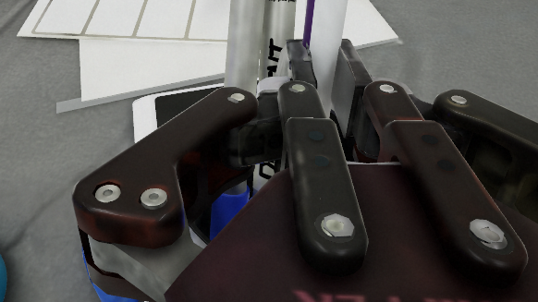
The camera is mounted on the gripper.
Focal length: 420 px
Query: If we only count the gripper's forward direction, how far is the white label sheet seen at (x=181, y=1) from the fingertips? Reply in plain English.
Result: To be level with the white label sheet seen at (x=181, y=1), the gripper must still advance 270 millimeters.
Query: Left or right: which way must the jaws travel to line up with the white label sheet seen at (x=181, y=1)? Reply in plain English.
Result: To grasp the white label sheet seen at (x=181, y=1), the jaws have to slide left.
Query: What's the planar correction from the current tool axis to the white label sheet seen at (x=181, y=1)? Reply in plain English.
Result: In the gripper's own frame, pointing the fingers straight at the white label sheet seen at (x=181, y=1) calls for a shift of 92 millimeters left and 61 millimeters down.
